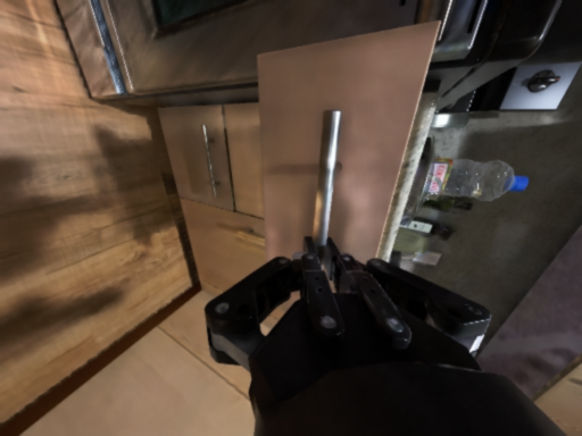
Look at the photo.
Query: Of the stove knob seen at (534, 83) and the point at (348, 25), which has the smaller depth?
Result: the point at (348, 25)
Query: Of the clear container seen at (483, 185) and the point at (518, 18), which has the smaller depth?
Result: the point at (518, 18)
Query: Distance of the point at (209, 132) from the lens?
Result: 51.8 cm
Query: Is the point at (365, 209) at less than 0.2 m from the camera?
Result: yes
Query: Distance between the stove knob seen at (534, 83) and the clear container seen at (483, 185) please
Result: 30.1 cm
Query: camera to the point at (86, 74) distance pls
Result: 49.0 cm
